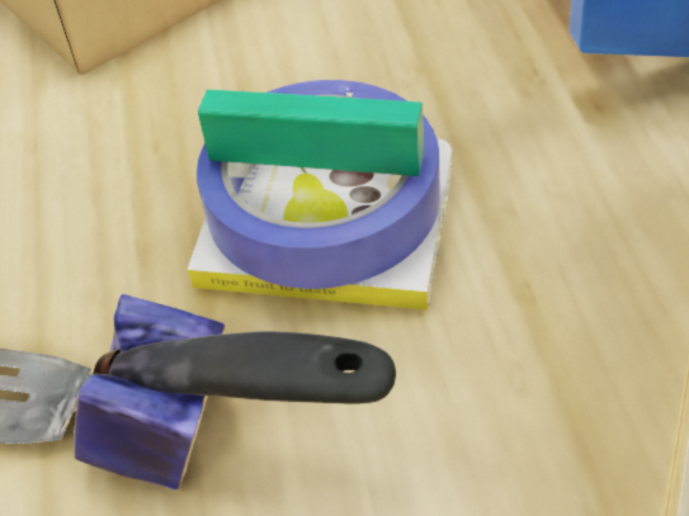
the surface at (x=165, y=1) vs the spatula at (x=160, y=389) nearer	the spatula at (x=160, y=389)
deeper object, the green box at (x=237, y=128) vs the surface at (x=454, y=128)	the surface at (x=454, y=128)
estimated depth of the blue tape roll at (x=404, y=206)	43.3 centimetres
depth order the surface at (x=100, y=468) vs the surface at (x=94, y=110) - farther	the surface at (x=94, y=110)
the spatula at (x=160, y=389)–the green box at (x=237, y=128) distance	12.1 centimetres
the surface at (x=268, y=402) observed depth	42.2 centimetres
